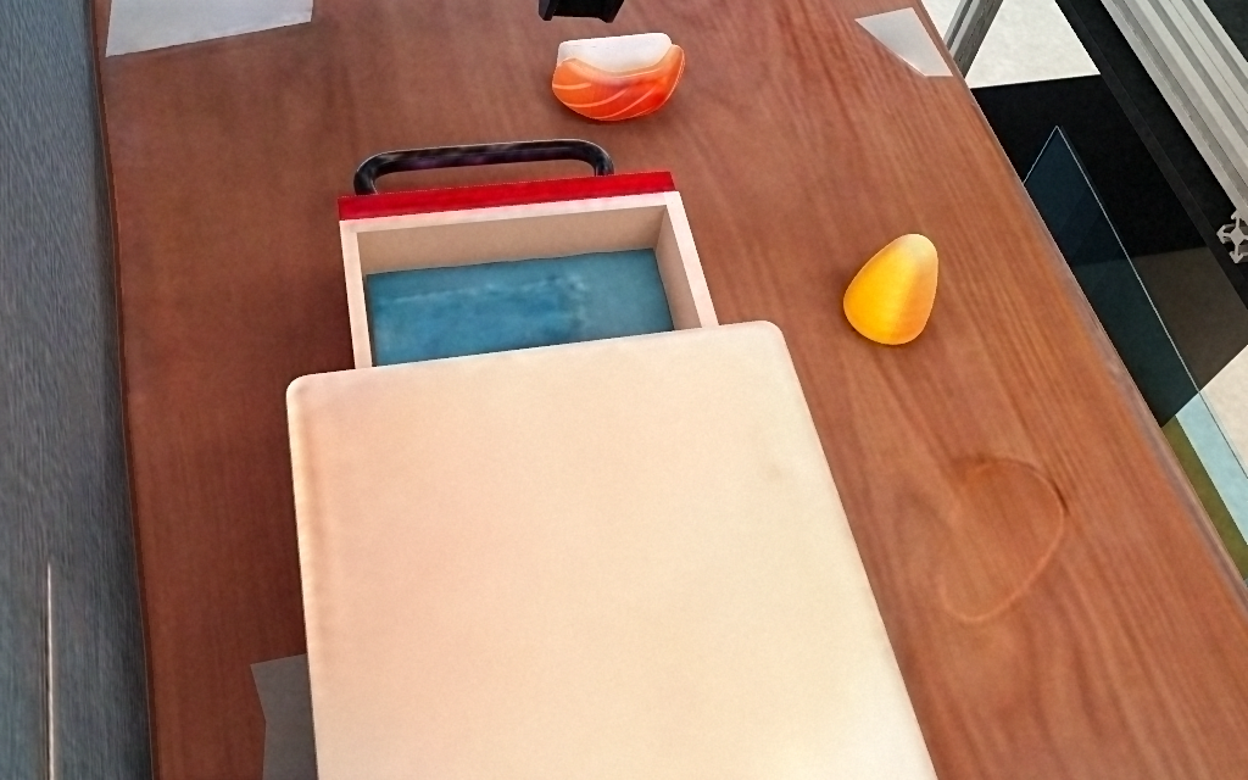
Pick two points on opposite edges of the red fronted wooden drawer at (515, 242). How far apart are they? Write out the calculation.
Physical size: about 11.1 cm
Edge pixels: (343, 263), (688, 222)
Apparent size = sqrt((688 - 343)^2 + (263 - 222)^2) = 347 px
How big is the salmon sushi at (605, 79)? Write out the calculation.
Physical size: about 5.7 cm
Edge pixels: (552, 84), (682, 72)
Apparent size = sqrt((682 - 552)^2 + (84 - 72)^2) = 131 px
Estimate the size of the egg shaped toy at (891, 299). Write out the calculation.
Physical size: about 4.5 cm
Edge pixels: (859, 332), (937, 254)
Apparent size = sqrt((937 - 859)^2 + (332 - 254)^2) = 110 px
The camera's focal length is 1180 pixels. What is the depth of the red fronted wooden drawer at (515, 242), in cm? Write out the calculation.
Distance from the camera = focal length * physical size / apparent size = 1180 * 11.1 / 347 = 37.7 cm
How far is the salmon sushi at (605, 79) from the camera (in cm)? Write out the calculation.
Distance from the camera = focal length * physical size / apparent size = 1180 * 5.7 / 131 = 51.3 cm
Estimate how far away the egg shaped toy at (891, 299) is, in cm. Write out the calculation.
Distance from the camera = focal length * physical size / apparent size = 1180 * 4.5 / 110 = 48.3 cm
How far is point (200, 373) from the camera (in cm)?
43.1
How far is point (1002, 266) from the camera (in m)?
0.504
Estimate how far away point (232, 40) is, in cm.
51.8
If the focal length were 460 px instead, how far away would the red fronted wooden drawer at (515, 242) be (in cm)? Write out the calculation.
Distance from the camera = focal length * physical size / apparent size = 460 * 11.1 / 347 = 14.7 cm
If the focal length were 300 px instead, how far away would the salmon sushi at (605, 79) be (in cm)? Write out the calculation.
Distance from the camera = focal length * physical size / apparent size = 300 * 5.7 / 131 = 13.1 cm
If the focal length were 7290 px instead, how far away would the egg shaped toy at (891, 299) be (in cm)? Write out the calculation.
Distance from the camera = focal length * physical size / apparent size = 7290 * 4.5 / 110 = 298.2 cm
